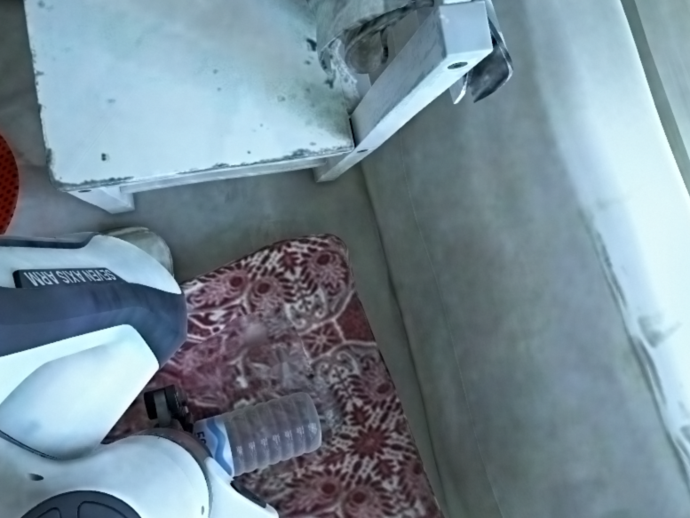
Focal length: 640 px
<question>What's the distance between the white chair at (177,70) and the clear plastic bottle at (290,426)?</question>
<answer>356 mm</answer>
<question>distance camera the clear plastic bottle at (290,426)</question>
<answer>641 mm</answer>
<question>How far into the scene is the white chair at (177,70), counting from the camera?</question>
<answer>546 mm</answer>
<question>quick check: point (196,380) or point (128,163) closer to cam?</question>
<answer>point (128,163)</answer>
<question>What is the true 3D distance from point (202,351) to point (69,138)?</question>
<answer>260 mm</answer>
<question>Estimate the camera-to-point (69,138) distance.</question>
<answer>528 mm</answer>
